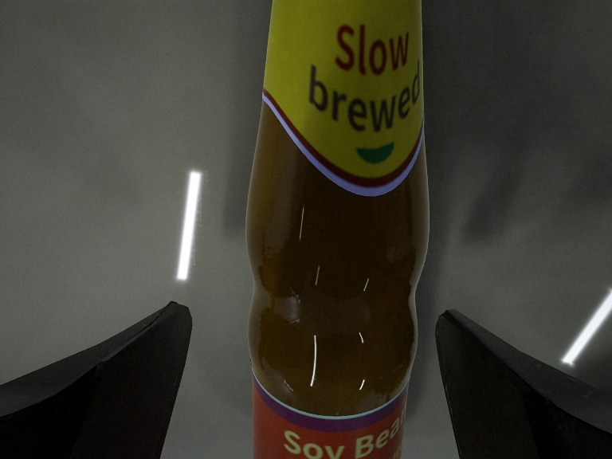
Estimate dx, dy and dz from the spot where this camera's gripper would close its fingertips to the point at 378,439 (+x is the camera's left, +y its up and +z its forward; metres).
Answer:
(-0.021, -0.042, 0.002)

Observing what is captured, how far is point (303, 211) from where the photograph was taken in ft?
0.346

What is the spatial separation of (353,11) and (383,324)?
0.249 feet

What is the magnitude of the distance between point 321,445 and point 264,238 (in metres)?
0.069

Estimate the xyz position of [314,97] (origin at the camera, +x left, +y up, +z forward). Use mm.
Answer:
(-2, 28, 96)

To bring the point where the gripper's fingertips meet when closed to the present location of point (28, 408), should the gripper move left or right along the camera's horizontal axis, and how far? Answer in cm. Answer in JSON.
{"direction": "left", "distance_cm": 4.5}

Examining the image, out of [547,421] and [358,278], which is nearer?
[547,421]

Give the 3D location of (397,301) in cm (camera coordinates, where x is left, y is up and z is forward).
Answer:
(-2.4, -1.9, 12.0)

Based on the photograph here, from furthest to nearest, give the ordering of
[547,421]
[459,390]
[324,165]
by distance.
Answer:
[459,390] > [324,165] > [547,421]

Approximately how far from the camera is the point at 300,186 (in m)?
0.104

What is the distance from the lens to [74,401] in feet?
0.283

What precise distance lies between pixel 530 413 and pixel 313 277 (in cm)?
5.2

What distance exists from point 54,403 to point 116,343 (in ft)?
0.090

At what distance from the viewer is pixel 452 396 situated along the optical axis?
129 millimetres

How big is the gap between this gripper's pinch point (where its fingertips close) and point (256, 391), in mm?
35

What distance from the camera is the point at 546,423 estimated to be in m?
0.080

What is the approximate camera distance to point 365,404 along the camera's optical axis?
0.131 m

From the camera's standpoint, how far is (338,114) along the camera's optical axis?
0.096 meters

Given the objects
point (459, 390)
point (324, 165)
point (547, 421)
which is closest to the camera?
point (547, 421)

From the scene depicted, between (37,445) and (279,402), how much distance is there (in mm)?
73

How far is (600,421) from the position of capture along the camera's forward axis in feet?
0.226

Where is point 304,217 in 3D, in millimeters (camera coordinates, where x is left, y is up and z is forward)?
(0, 3, 106)

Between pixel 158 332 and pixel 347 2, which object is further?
pixel 158 332

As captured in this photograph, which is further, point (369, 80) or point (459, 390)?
point (459, 390)

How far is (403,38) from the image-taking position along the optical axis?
95 mm

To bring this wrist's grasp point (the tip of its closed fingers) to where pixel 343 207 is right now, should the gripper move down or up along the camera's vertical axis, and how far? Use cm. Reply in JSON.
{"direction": "up", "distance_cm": 2.8}
